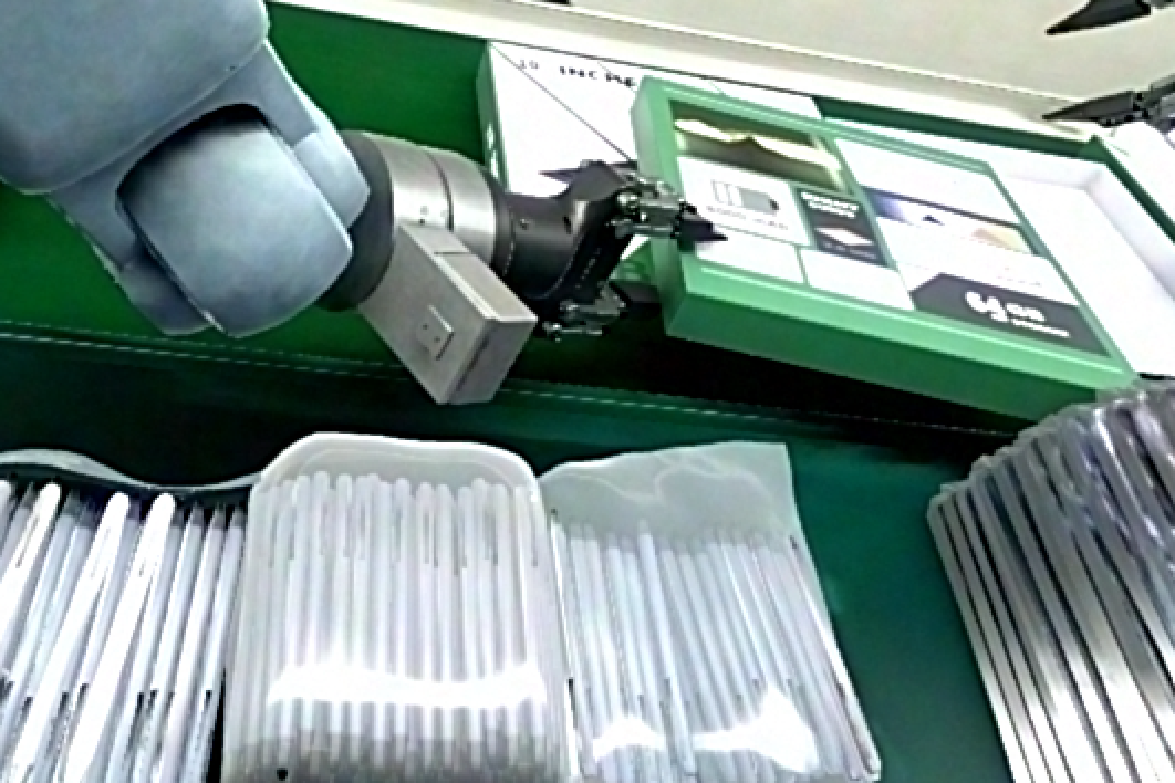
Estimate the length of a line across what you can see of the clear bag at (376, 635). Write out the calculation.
Real size ≈ 13.2 cm
Edges: (230, 628), (559, 645)
Size in pixels = √((559 − 230)² + (645 − 628)²) = 329 px
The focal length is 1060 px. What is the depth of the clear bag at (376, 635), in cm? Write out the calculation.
Distance from the camera = focal length × real size / size in pixels = 1060 × 13.2 / 329 = 42.5 cm
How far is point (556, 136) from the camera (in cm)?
73.0
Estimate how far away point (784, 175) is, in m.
0.67
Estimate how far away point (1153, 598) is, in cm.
46.5
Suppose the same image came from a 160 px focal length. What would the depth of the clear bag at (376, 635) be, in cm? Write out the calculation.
Distance from the camera = focal length × real size / size in pixels = 160 × 13.2 / 329 = 6.4 cm
